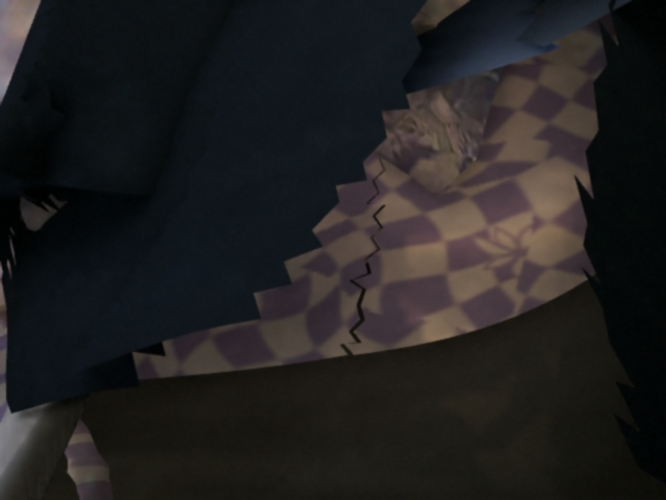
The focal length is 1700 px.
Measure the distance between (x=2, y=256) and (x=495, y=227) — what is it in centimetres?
14.9

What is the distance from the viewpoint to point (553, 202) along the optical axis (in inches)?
20.13

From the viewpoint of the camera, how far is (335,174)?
0.420 metres

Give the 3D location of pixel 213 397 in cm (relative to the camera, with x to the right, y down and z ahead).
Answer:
(-3.8, 4.6, 53.7)

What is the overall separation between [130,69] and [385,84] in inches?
4.00

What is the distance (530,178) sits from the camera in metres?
0.520

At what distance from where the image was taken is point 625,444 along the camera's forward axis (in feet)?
1.580

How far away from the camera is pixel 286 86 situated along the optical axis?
47.1cm

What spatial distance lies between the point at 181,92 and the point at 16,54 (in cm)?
9.3

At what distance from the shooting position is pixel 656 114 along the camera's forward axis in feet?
1.569

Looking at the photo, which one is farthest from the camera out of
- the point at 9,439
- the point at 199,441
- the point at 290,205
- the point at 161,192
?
the point at 199,441

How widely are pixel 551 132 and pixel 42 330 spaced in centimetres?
16.8

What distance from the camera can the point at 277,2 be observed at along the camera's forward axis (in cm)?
50.9

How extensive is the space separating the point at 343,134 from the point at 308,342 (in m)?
0.086

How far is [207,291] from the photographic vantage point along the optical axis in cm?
40.1

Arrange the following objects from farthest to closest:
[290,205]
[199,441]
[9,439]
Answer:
[199,441] → [9,439] → [290,205]

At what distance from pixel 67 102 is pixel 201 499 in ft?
0.415

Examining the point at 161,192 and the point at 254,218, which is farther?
the point at 161,192

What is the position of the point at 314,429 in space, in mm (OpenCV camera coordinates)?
(-6, 55, 518)

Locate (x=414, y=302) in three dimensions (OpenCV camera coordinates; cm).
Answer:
(2.4, 1.5, 49.8)

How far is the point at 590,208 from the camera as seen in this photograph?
435mm

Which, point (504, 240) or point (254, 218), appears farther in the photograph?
point (504, 240)

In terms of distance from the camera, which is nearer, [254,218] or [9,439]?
[254,218]
